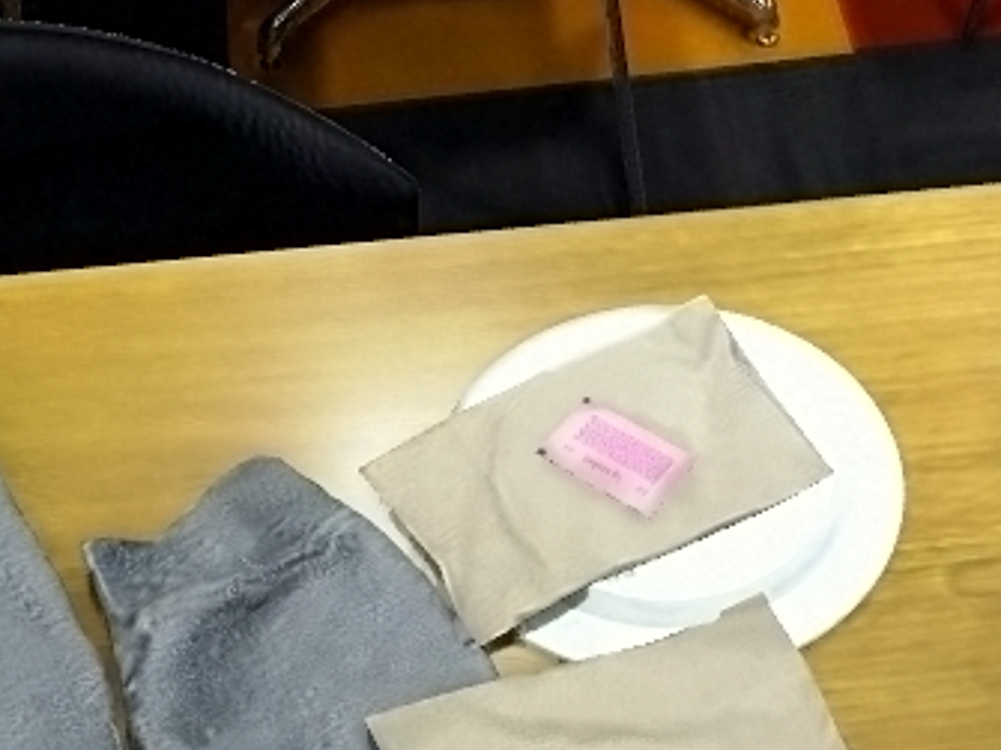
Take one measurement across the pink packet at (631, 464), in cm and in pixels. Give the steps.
True span: about 5.5 cm
Opposite edges: (558, 424), (675, 489)
Span in the image = sqrt((675 - 558)^2 + (489 - 424)^2) = 134 px
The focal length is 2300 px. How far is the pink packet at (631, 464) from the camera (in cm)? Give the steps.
Distance from the camera = focal length * true span / span in the image = 2300 * 5.5 / 134 = 94.4 cm
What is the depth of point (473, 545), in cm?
90.1
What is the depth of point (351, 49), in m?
2.268
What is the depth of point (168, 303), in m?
1.007
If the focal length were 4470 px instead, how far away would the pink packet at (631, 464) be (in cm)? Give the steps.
Distance from the camera = focal length * true span / span in the image = 4470 * 5.5 / 134 = 183.5 cm
